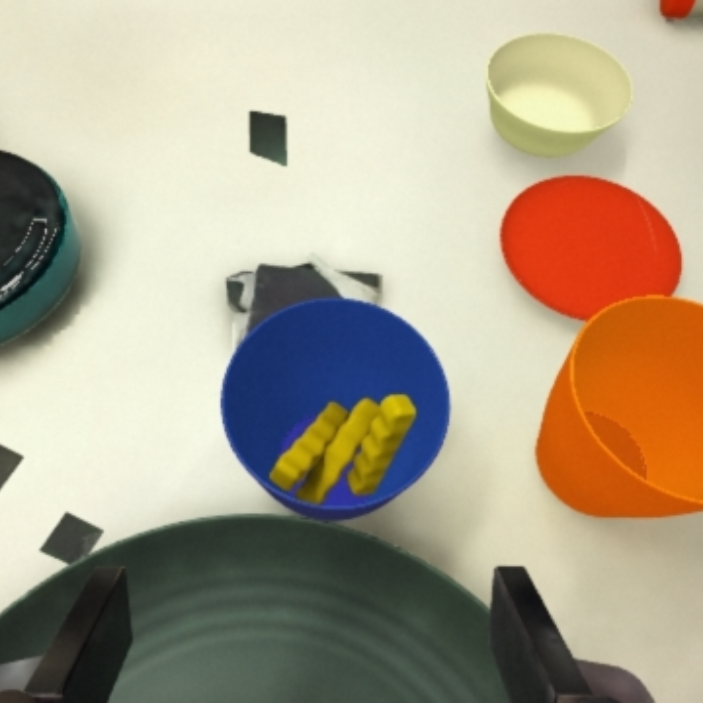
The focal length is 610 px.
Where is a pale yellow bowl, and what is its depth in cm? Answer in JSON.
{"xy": [561, 84], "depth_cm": 37.8}
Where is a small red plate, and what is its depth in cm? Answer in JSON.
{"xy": [565, 254], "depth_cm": 32.6}
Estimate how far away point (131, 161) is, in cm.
35.8
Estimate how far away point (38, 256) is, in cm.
28.7
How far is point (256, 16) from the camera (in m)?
0.423
